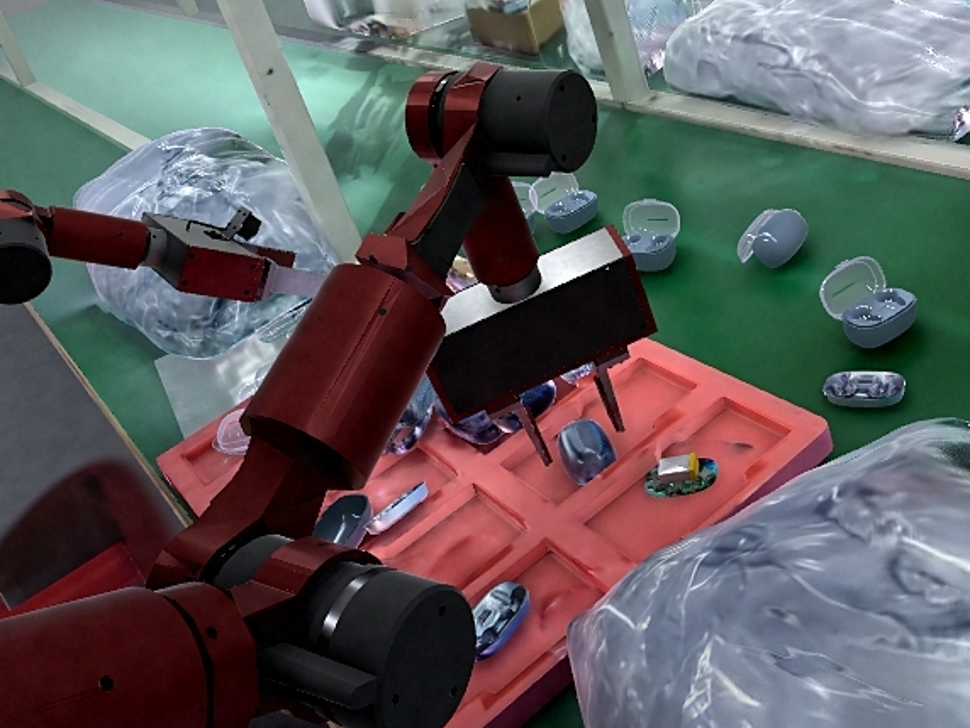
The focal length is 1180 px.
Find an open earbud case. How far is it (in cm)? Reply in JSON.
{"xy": [870, 311], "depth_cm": 94.8}
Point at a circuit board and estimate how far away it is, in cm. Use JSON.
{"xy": [675, 477], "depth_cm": 83.9}
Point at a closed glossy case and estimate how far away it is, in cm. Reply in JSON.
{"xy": [579, 450], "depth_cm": 88.5}
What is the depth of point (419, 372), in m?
0.615
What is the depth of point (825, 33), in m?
1.339
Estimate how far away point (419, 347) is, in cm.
61.1
